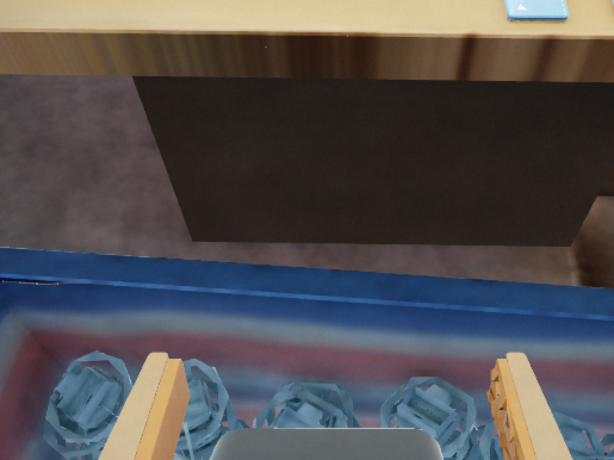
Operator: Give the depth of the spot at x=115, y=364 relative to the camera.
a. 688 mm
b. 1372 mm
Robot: a. 688 mm
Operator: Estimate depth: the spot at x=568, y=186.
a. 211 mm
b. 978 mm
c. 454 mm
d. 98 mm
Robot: b. 978 mm
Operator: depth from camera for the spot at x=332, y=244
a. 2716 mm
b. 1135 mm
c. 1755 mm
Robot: b. 1135 mm
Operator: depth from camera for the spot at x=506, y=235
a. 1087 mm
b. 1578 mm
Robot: a. 1087 mm
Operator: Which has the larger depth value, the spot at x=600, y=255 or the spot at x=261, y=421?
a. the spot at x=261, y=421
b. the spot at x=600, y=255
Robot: b. the spot at x=600, y=255
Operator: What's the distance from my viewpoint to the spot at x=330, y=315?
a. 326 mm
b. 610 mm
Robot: b. 610 mm
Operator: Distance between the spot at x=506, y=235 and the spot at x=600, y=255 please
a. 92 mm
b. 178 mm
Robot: b. 178 mm
